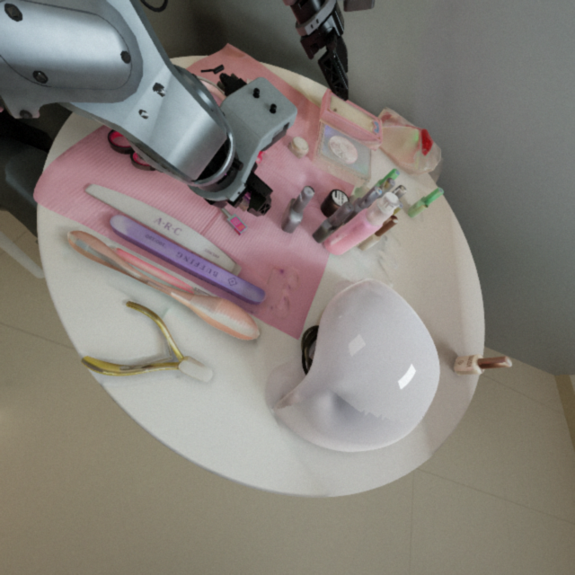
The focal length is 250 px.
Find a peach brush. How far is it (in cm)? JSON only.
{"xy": [241, 323], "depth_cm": 26.0}
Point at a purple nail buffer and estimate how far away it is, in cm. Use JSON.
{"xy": [172, 252], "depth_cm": 27.5}
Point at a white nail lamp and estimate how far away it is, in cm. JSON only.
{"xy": [396, 359], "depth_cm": 22.1}
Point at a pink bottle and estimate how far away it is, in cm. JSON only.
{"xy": [355, 227], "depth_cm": 32.9}
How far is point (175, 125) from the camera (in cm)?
14.0
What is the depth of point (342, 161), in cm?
42.9
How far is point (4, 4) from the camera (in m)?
0.08
